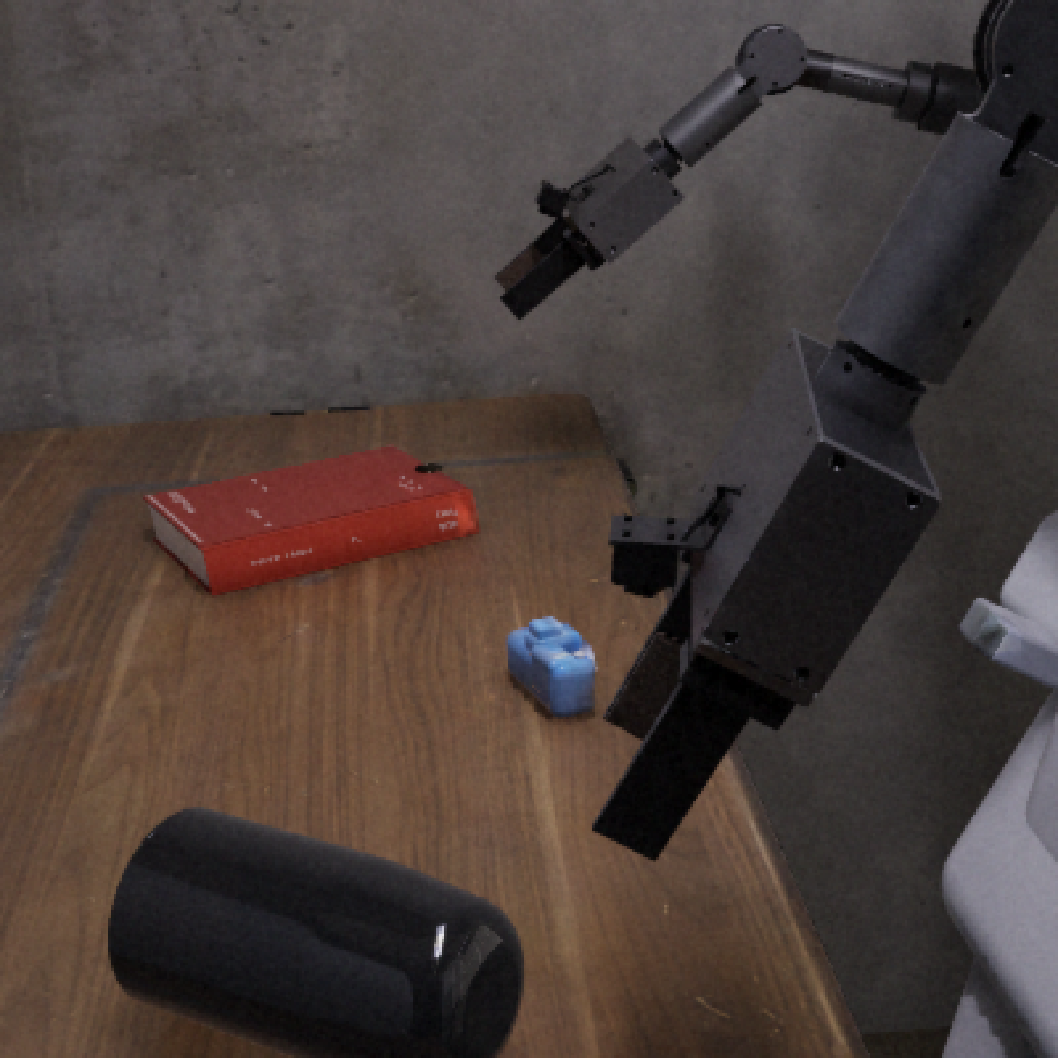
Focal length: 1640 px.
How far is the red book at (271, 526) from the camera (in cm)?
137.0
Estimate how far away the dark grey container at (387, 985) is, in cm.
73.5
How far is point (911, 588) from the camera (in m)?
1.88
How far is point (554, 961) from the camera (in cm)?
80.1
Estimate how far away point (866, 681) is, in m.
1.92
